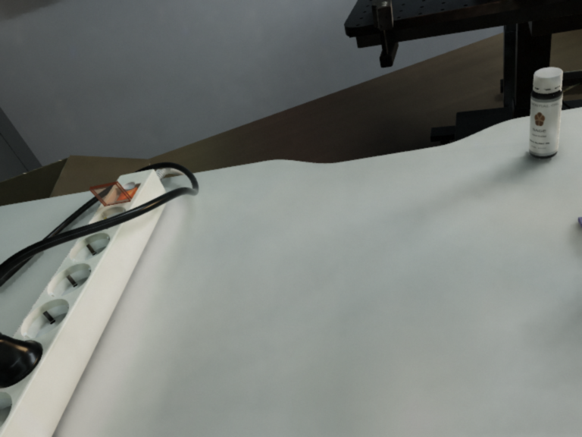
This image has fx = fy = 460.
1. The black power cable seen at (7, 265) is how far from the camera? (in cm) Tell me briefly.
30.4 cm from the camera.
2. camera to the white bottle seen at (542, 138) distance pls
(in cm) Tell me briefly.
Estimated at 40.6 cm.
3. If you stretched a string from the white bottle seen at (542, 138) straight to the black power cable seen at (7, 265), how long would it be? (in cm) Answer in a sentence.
My estimate is 43.2 cm.
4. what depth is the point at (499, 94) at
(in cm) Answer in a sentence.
It's 200.0 cm away.
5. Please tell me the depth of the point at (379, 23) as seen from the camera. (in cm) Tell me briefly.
Roughly 63.7 cm from the viewpoint.
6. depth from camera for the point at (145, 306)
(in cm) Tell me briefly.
Estimated at 41.0 cm.
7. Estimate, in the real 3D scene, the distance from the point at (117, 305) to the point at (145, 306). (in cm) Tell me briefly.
approx 3.3 cm
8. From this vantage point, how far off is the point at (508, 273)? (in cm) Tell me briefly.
About 33.2 cm from the camera.
